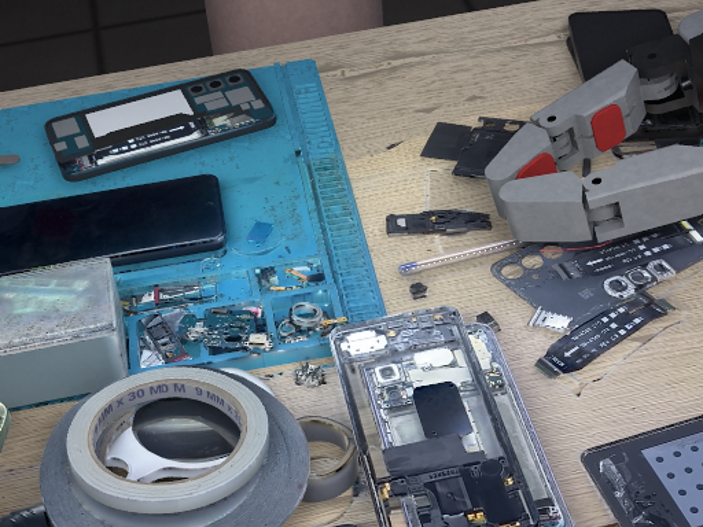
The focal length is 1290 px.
In this image, is point 70,166 over 70 cm away from the camera? Yes or no? Answer: yes
From where this photo was taken, how far away is the open phone near 106,132? Tell me briefly. Answer: It's 93 cm away.
Range to the black speaker module near 418,227? Tell me briefly. Answer: Depth: 83 cm.
Checking: how far is point 256,0 from my camera right now? Tell me briefly. Answer: That's 107 cm.
Check which of point 33,371 and point 483,132 is farther from the camera. Tell me briefly. Answer: Point 483,132 is further away.
Work out how far the tape roll near 225,390 is from the open phone near 106,132. Tell me briefly. Answer: Roughly 30 cm.
